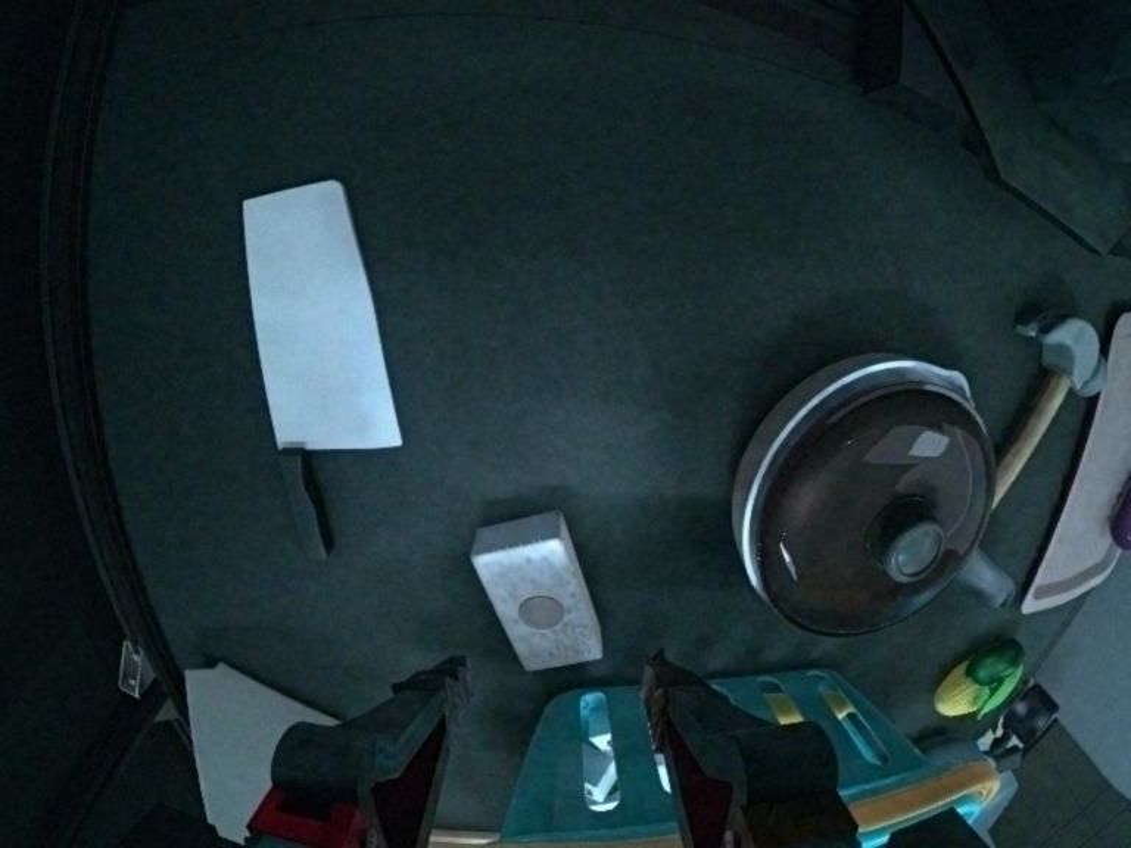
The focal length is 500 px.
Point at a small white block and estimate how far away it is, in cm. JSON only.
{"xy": [504, 554], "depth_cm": 18.5}
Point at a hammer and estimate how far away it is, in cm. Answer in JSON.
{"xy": [1061, 330], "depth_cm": 14.5}
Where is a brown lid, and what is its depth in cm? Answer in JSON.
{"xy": [844, 567], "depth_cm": 16.3}
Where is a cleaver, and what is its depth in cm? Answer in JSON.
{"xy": [324, 289], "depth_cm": 16.4}
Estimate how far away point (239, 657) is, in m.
0.246
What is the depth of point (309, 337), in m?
0.170
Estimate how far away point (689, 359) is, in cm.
17.9
